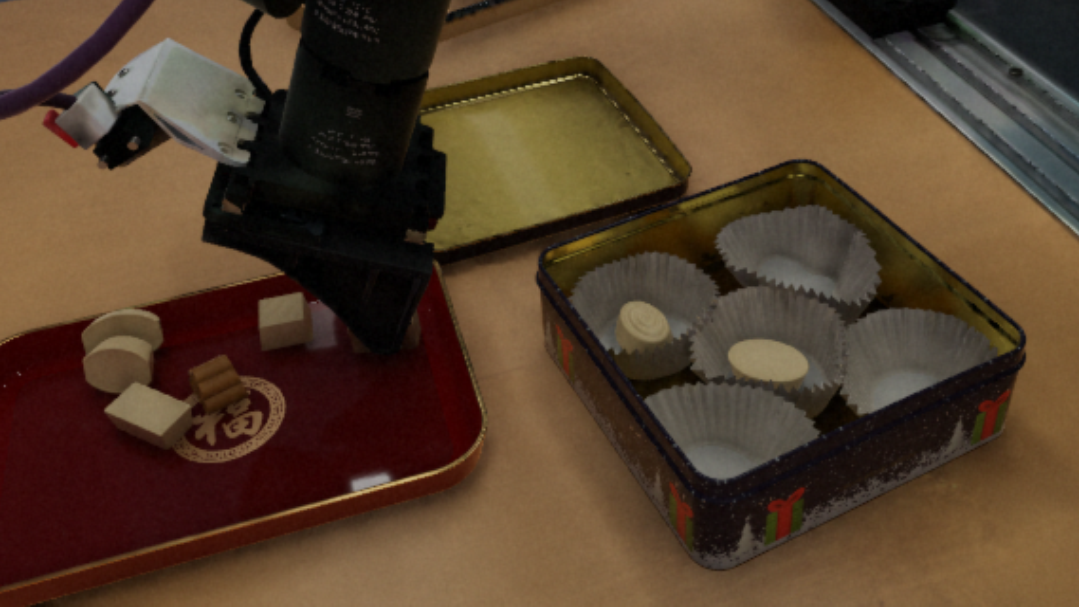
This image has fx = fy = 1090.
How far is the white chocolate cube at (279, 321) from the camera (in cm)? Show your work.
Actual size: about 2.8 cm
Opposite edges: (260, 325), (310, 315)
Size in the image = sqrt((310 - 260)^2 + (325 - 315)^2) = 51 px
Depth = focal length * actual size / size in the image = 1090 * 2.8 / 51 = 59.8 cm
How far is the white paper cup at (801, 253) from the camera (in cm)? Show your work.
Actual size: about 8.6 cm
Opposite edges: (728, 225), (879, 284)
Size in the image = sqrt((879 - 728)^2 + (284 - 225)^2) = 162 px
Depth = focal length * actual size / size in the image = 1090 * 8.6 / 162 = 57.9 cm
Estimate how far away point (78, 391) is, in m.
0.56
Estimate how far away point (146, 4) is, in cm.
29.4
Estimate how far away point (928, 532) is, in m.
0.47
